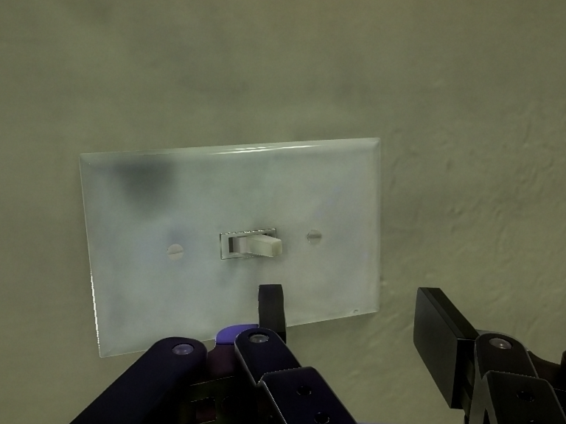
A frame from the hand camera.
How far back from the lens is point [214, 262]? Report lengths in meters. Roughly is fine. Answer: 0.20 m
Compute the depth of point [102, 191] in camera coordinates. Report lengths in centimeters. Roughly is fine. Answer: 18 cm
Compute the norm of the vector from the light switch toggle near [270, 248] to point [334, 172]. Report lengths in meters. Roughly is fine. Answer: 0.04 m
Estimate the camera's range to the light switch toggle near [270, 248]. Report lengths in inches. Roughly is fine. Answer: 8 in
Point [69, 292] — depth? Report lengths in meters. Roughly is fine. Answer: 0.19 m
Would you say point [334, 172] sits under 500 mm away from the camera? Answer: Yes
